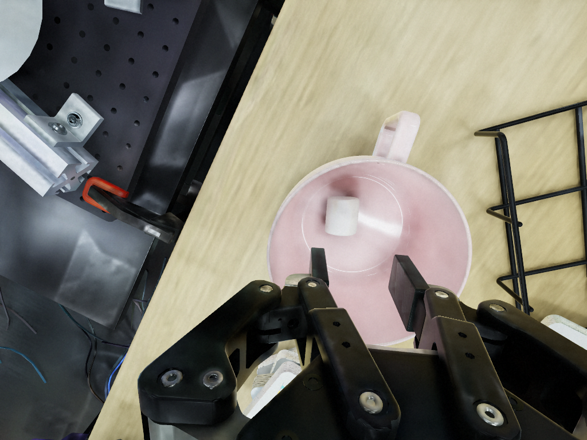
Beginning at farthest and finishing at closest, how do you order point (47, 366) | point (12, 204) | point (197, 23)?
point (47, 366), point (12, 204), point (197, 23)

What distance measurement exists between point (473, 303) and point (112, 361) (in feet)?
4.766

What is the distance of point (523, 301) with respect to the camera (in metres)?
0.227

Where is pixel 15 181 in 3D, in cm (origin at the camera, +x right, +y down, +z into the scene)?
(-31.0, -4.3, 34.1)

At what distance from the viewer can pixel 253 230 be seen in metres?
0.286

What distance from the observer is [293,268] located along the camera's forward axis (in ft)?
0.831

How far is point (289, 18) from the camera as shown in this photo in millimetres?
240

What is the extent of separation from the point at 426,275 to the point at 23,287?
1.559 metres

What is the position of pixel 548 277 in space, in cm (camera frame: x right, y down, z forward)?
(22.8, 5.1, 27.4)

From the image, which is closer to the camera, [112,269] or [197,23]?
[197,23]

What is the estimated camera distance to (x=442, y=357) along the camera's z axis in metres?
0.086

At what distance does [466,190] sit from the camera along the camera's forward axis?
261 mm

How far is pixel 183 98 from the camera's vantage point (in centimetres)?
30.9

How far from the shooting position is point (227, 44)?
0.294 meters

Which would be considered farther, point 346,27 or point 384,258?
point 384,258

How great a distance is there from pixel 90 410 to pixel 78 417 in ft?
0.272

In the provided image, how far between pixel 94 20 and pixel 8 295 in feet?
4.744
